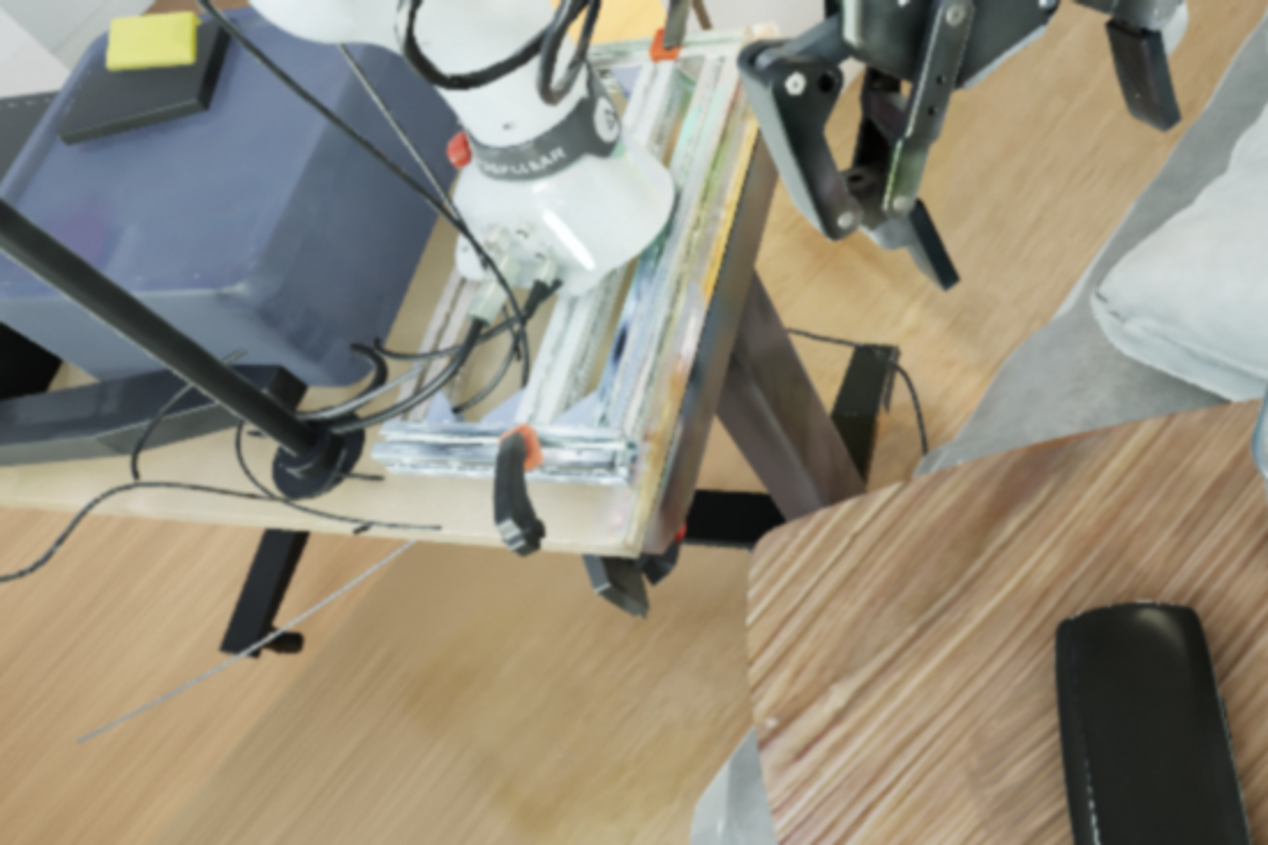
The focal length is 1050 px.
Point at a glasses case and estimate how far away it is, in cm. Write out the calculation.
Position in the image: (1162, 832)
Edges: (1069, 823), (1242, 791)
Size in the image = √((1242 − 1069)² + (823 − 791)²) = 176 px
Actual size ≈ 6.4 cm
Distance from the camera = focal length × actual size ÷ size in the image = 1050 × 6.4 ÷ 176 = 38.2 cm
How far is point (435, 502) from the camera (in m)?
0.94
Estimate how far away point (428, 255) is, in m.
1.10
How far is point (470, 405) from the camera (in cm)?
93.9
